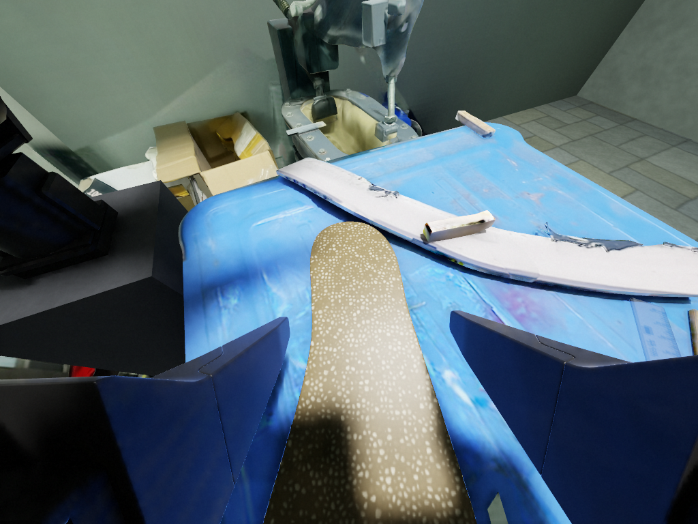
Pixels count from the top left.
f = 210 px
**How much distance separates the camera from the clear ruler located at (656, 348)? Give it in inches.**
about 5.3 inches

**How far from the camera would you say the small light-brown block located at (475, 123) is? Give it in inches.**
about 10.8 inches

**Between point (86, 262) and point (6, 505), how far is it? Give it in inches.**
about 9.6 inches

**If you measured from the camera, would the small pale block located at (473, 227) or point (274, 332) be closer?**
point (274, 332)

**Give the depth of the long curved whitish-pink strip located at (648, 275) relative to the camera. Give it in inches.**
about 6.0 inches

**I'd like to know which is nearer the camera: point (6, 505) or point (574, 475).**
point (6, 505)

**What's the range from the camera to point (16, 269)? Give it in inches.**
about 6.6 inches

